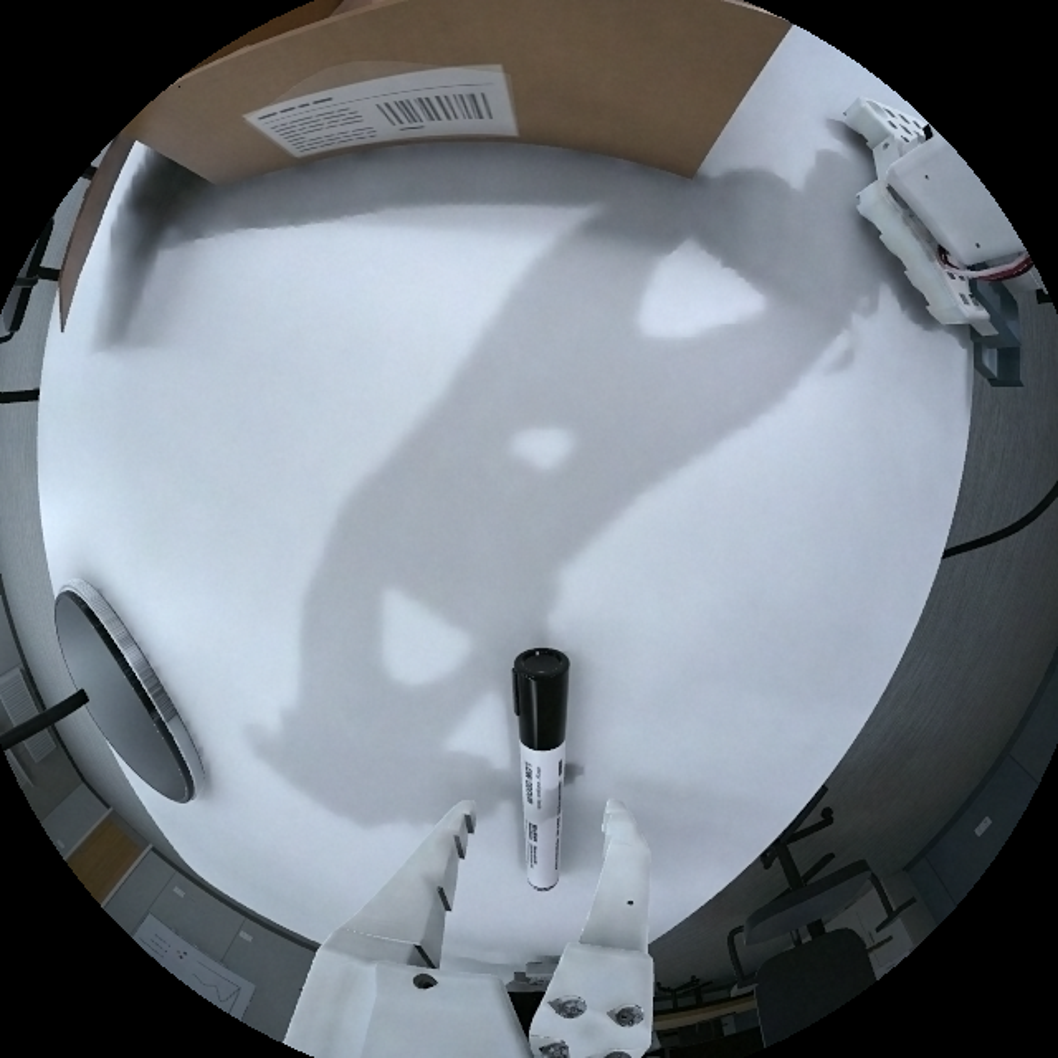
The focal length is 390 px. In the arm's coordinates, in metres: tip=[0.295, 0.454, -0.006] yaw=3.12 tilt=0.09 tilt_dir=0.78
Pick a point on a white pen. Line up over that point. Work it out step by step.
White pen: at (544, 843)
Spot straight below the gripper: (522, 757)
Error right in the image: about 0.010 m
Error up in the image: about -0.039 m
Image right, in the arm's axes = (cos(yaw), sin(yaw)) = (cos(3.12), sin(3.12)) = (-1.000, 0.022)
Image up, in the arm's axes = (-sin(yaw), cos(yaw)) = (-0.022, -1.000)
Move = error right * image right + error up * image up = 0.010 * (-1.000, 0.022) + (-0.039) * (-0.022, -1.000) = (-0.009, 0.039) m
Target = tip + move = (0.295, 0.454) + (-0.009, 0.039) = (0.286, 0.493) m
Length of the move = sqrt((-0.009)^2 + 0.039^2) = 0.040 m
Lined up to begin with (within 0.02 m)? 0.040 >= 0.02, so no
